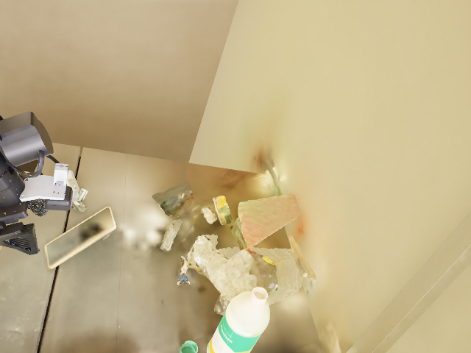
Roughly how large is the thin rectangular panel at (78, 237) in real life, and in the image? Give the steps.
Actual size: about 22.8 cm
Edge pixels: (45, 259), (113, 216)
Size in pixels = sqrt((113 - 45)^2 + (259 - 216)^2) = 80 px
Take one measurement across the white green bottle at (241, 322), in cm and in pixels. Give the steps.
Actual size: about 9.1 cm
Edge pixels: (224, 314), (261, 333)
Size in pixels = sqrt((261 - 224)^2 + (333 - 314)^2) = 42 px
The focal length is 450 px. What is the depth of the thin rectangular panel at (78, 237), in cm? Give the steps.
Distance = focal length * actual size / size in pixels = 450 * 22.8 / 80 = 128.2 cm
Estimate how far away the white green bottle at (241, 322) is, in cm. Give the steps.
Distance = focal length * actual size / size in pixels = 450 * 9.1 / 42 = 97.5 cm
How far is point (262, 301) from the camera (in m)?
0.942
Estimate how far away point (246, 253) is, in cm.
118.4
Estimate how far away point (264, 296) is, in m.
0.962
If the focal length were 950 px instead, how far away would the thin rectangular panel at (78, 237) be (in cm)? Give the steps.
Distance = focal length * actual size / size in pixels = 950 * 22.8 / 80 = 270.8 cm
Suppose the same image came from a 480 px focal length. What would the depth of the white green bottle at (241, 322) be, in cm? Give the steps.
Distance = focal length * actual size / size in pixels = 480 * 9.1 / 42 = 104.0 cm
